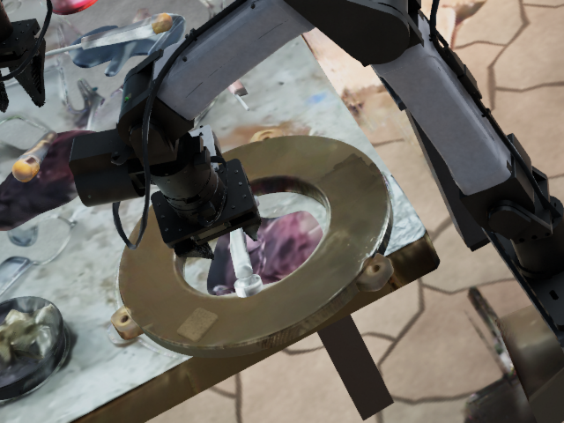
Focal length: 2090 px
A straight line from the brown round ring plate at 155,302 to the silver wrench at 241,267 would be 0.4 ft long.
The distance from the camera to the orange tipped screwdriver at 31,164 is 8.3 ft.
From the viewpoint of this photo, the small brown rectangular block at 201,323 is 7.4 ft away.
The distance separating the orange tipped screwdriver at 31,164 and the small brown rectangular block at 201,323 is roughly 1.3 ft.
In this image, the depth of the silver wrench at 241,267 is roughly 7.5 ft.
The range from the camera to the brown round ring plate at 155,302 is 7.6 ft.
